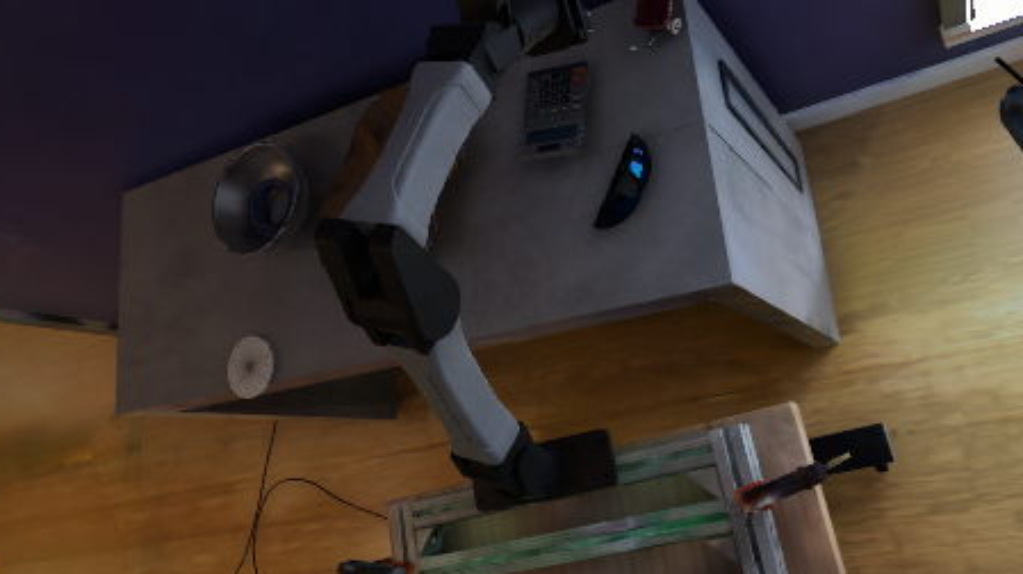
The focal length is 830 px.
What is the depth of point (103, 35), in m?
1.184
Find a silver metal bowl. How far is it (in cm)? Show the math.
Pixel: (242, 169)
Edge pixels: (259, 141), (259, 252)
Span in pixels = 252 − 141 = 111 px
True span ≈ 18.9 cm
Distance from the camera = focal length × true span ÷ span in pixels = 830 × 18.9 ÷ 111 = 141.3 cm
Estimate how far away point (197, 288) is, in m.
1.515
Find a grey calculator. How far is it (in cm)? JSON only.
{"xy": [545, 101], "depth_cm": 120.1}
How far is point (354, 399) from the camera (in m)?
2.049
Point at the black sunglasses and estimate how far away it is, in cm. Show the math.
Pixel: (616, 203)
Edge pixels: (610, 227), (645, 143)
Span in pixels = √((645 − 610)² + (227 − 143)²) = 91 px
True span ≈ 12.2 cm
Distance from the camera = focal length × true span ÷ span in pixels = 830 × 12.2 ÷ 91 = 111.3 cm
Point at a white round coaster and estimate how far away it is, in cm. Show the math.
Pixel: (251, 354)
Edge pixels: (250, 337), (250, 398)
Span in pixels = 398 − 337 = 61 px
True span ≈ 10.4 cm
Distance from the camera = focal length × true span ÷ span in pixels = 830 × 10.4 ÷ 61 = 141.5 cm
